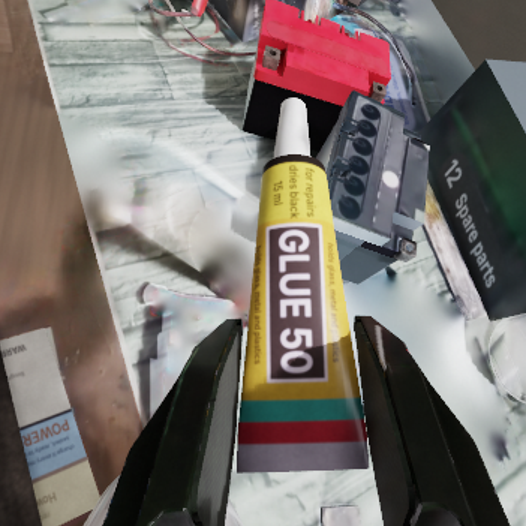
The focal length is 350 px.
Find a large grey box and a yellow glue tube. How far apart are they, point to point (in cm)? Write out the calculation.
Large grey box: at (495, 197), depth ≈ 32.0 cm
Yellow glue tube: at (301, 402), depth ≈ 8.7 cm
Difference in the image plane ≈ 20.6 cm
Depth difference = 32.0 - 8.7 = 23.3 cm
Distance = √(difference in the image plane² + depth difference²) = √(20.6² + 23.3²) = 31.1 cm
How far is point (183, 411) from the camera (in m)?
0.07
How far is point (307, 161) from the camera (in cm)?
9.9
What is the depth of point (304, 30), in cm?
28.4
